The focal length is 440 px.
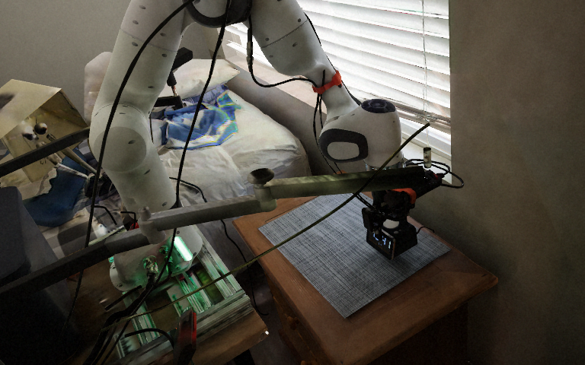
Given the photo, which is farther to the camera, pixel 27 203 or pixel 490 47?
pixel 27 203

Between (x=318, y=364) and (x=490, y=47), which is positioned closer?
(x=490, y=47)

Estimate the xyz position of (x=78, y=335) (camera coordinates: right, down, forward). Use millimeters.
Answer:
(-457, 328, 950)

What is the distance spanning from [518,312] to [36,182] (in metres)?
1.733

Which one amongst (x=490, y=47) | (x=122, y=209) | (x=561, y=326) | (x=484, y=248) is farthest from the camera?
(x=122, y=209)

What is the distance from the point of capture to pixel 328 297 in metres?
1.059

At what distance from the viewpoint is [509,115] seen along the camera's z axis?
34.89 inches

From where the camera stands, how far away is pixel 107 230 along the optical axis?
4.847 feet

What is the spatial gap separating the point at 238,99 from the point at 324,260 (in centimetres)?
127.2

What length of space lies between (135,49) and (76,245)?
0.884 meters

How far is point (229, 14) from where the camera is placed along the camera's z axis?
76.8cm

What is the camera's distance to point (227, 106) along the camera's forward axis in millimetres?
2121

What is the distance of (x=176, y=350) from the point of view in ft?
2.717

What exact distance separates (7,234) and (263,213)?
70.8 cm

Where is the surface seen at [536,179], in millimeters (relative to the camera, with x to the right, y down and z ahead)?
(490, -5, 890)

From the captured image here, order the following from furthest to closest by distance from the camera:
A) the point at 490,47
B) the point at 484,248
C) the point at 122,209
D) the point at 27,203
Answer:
1. the point at 27,203
2. the point at 122,209
3. the point at 484,248
4. the point at 490,47

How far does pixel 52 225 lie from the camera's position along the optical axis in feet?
4.906

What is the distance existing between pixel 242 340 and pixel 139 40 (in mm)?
606

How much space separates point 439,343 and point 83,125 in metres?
1.550

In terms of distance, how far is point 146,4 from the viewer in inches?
31.08

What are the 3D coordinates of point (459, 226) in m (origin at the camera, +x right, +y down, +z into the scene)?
(0.449, 0.118, 1.192)

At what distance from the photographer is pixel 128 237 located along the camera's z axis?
0.680 metres

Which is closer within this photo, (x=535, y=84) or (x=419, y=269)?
(x=535, y=84)
